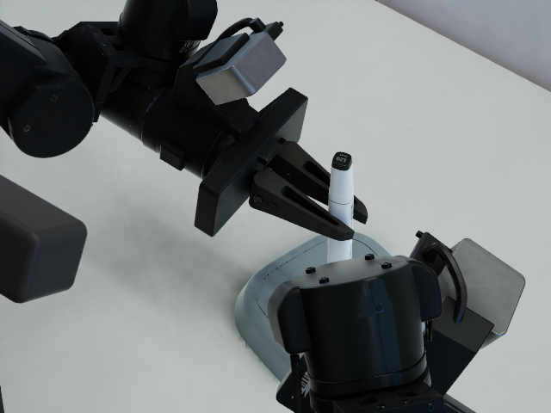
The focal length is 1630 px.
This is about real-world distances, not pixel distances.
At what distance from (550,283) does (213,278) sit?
0.819ft

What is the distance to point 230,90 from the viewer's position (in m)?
1.025

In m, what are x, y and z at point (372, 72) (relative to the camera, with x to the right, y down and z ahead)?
(0.080, -0.111, 1.350)

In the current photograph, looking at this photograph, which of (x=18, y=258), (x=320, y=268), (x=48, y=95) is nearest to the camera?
(x=18, y=258)

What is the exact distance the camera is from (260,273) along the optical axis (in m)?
1.189

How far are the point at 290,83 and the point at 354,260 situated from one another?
58.3 cm

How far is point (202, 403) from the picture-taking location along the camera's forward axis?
1.147 meters

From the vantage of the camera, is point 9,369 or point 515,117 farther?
point 515,117

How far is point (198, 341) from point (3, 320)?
0.480 ft

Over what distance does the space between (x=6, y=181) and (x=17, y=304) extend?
0.507 m

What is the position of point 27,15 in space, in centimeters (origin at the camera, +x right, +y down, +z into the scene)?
(-21.4, -16.5, 140.6)

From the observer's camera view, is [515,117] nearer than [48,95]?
No

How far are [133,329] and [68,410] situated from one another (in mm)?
81

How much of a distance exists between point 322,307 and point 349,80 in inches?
24.83

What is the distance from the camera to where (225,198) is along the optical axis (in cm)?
106.6

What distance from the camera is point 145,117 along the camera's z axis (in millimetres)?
1097

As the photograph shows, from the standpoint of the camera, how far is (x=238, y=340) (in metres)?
1.181

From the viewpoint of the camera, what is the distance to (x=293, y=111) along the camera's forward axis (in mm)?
1098

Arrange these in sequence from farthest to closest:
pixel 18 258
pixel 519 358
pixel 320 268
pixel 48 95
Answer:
pixel 519 358, pixel 48 95, pixel 320 268, pixel 18 258

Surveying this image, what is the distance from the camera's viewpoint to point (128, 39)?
3.534ft

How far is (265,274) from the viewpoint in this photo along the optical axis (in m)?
1.186

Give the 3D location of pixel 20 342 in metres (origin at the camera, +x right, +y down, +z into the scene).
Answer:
(-0.186, 0.099, 1.185)

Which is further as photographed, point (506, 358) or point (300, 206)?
point (506, 358)
